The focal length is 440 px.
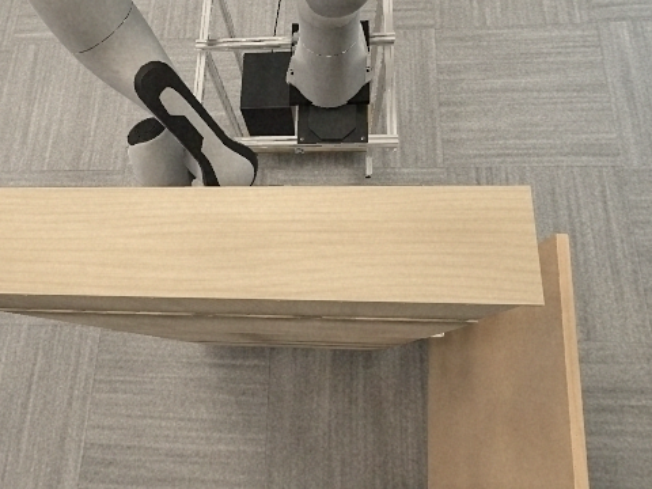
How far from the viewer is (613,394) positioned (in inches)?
56.31

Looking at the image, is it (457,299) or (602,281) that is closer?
(457,299)

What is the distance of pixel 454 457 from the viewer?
3.609ft

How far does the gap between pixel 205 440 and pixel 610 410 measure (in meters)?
1.267

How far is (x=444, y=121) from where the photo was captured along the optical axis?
5.553 feet

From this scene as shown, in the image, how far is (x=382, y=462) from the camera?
1.380 m

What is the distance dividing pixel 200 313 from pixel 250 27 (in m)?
1.645

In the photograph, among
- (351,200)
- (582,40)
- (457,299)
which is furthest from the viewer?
(582,40)

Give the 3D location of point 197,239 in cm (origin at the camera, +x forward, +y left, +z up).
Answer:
(41.9, 12.6, 0.5)

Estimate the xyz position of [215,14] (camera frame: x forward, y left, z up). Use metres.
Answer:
(1.850, 0.479, 0.991)

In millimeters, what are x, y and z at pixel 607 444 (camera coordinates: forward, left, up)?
(1392, -844, -604)

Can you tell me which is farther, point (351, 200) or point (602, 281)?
point (602, 281)

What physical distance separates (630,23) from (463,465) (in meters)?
1.778

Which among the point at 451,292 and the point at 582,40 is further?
the point at 582,40

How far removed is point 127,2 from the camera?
1.804 ft

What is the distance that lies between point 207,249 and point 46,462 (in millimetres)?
1452

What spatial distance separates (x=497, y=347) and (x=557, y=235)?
28.7 centimetres

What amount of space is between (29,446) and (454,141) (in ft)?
6.016

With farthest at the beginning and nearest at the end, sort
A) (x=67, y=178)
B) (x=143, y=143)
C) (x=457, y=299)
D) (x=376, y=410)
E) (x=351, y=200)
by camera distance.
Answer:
(x=67, y=178), (x=376, y=410), (x=143, y=143), (x=351, y=200), (x=457, y=299)

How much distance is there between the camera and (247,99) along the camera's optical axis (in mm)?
1333

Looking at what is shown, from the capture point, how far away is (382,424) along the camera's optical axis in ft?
4.624

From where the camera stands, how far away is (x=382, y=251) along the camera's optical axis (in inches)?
16.28

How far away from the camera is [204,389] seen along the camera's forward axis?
1.441 meters
